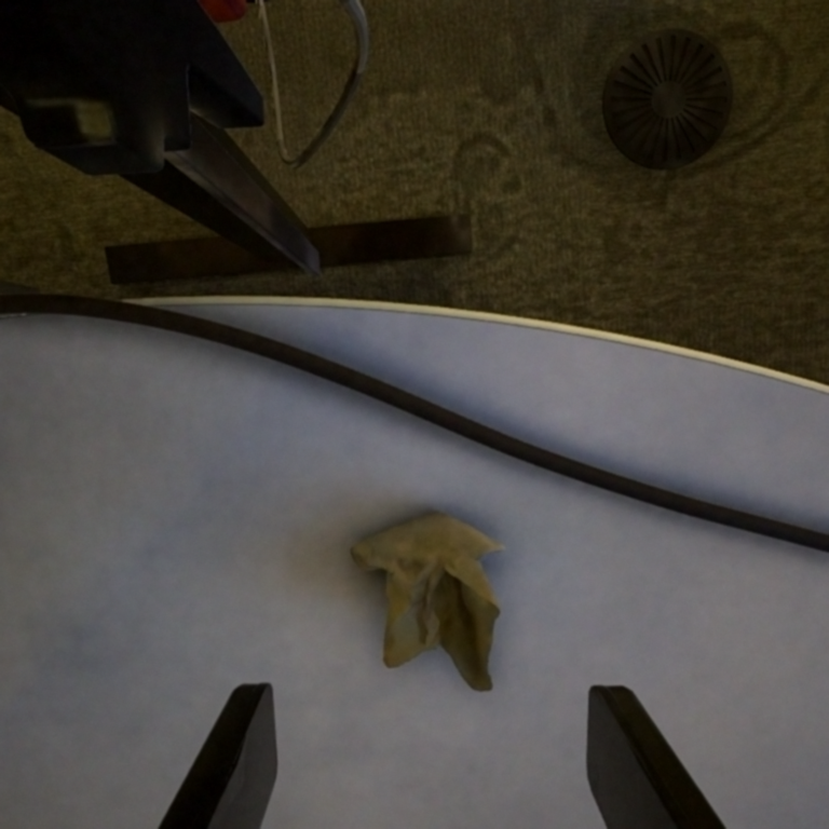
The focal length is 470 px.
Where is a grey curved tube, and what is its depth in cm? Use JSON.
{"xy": [362, 44], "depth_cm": 16.7}
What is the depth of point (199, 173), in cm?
15.9
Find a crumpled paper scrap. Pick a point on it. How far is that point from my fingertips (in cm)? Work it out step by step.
Where the fingertips would meet: at (431, 702), depth ~ 9.9 cm
Crumpled paper scrap: at (436, 593), depth ~ 14.4 cm
Ahead = object depth - fingertip depth = 14.4 - 9.9 = 4.5 cm
Right of the fingertips ~ 0.3 cm
Down from the fingertips ~ -0.6 cm
Straight-line distance = sqrt(ahead**2 + right**2 + down**2) = sqrt(4.5**2 + 0.3**2 + (-0.6)**2) = 4.5 cm
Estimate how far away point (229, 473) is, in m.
0.157
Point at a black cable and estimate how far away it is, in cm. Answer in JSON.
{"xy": [196, 330], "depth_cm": 13.9}
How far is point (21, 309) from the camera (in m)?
0.141
